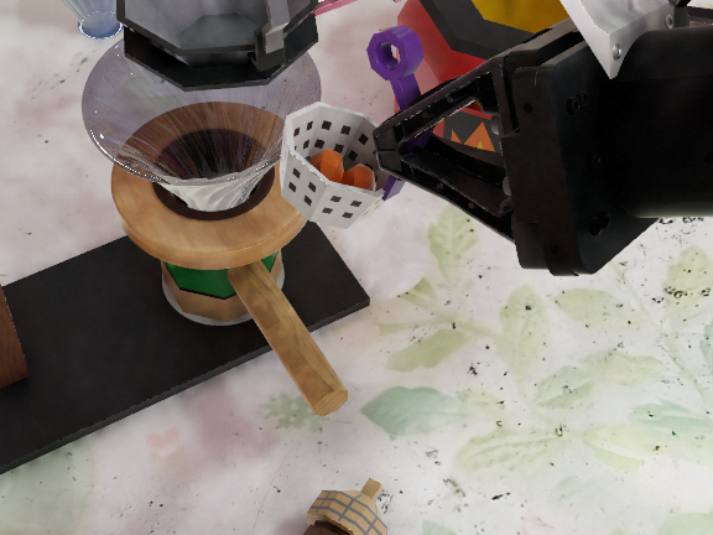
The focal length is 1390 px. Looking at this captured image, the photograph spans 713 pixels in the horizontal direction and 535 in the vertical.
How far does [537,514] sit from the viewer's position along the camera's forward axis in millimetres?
676

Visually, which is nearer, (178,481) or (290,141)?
(290,141)

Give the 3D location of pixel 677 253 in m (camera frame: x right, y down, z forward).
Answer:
(0.180, -0.008, 0.776)

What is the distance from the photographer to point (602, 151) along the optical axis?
42.2cm

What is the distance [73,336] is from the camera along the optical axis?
730mm

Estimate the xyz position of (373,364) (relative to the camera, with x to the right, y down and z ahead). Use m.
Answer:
(0.009, 0.051, 0.729)

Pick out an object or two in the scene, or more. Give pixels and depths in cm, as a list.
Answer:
- stand (136, 354): 72.3 cm
- acorn (352, 512): 63.6 cm
- mill (271, 304): 68.3 cm

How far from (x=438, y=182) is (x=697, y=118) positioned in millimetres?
110

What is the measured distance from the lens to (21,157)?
81.8 cm

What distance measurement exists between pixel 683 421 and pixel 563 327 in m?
0.08

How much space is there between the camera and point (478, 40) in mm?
737

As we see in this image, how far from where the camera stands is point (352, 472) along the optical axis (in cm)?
69.0

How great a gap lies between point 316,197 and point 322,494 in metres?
0.20

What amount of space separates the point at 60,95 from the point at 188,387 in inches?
9.13

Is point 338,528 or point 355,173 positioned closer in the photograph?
point 355,173

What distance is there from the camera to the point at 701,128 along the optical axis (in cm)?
40.1

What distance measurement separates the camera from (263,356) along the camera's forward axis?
0.73m

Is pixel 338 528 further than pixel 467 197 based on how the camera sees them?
Yes
